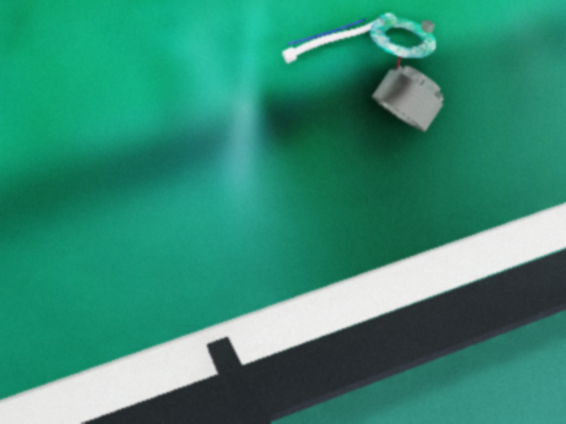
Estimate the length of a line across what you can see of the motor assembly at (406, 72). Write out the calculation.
True size ≈ 9.3 cm
Edges: (405, 19), (408, 122)
Apparent size = √((408 - 405)² + (122 - 19)²) = 103 px
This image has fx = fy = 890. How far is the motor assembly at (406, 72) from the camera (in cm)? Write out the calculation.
Depth = focal length × true size / apparent size = 890 × 9.3 / 103 = 80.4 cm
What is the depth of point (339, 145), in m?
0.80
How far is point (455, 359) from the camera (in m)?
0.86
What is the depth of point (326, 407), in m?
0.82
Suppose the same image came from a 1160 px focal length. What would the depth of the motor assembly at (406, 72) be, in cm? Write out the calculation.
Depth = focal length × true size / apparent size = 1160 × 9.3 / 103 = 104.7 cm
